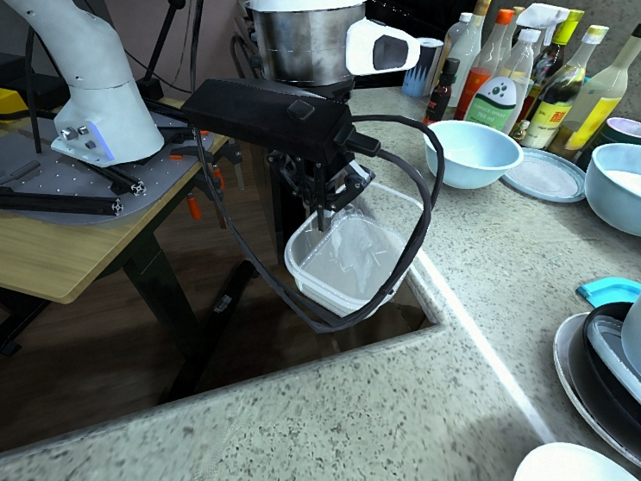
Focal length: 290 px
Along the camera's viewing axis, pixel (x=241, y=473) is 27.6 centimetres out.
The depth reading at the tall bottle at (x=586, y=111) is 60.2 centimetres.
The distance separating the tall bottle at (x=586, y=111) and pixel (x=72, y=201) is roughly 101.4 centimetres.
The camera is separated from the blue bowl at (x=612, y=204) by 48.8 centimetres.
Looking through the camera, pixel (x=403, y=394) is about 32.9 centimetres away.
